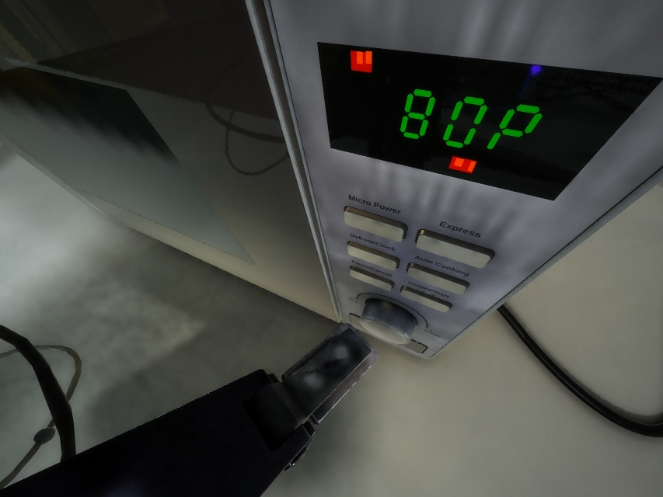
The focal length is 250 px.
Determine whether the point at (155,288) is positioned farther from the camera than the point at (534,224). Yes.
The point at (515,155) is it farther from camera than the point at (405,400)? No.
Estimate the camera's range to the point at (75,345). Estimated at 25.7 cm.
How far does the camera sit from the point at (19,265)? Close to 32.1 cm.
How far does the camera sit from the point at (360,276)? 12.7 cm.
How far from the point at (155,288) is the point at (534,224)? Roughly 33.0 cm in a straight line.
